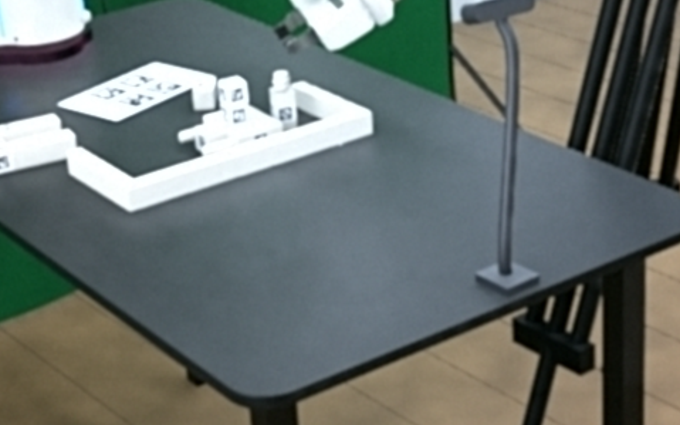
As seen in the photo, which lies farther from the camera: the surface at (x=232, y=387) or the white rectangular block @ (x=278, y=93)?
Answer: the white rectangular block @ (x=278, y=93)
As seen in the photo, which lies farther from the camera: the surface at (x=445, y=6) or the surface at (x=111, y=148)?
Answer: the surface at (x=445, y=6)
As seen in the photo, which lies farther from the camera: the surface at (x=369, y=56) or the surface at (x=325, y=14)?
Answer: the surface at (x=369, y=56)
As seen in the photo, which lies farther from the camera: the surface at (x=408, y=383) or the surface at (x=425, y=215)?
Answer: the surface at (x=408, y=383)
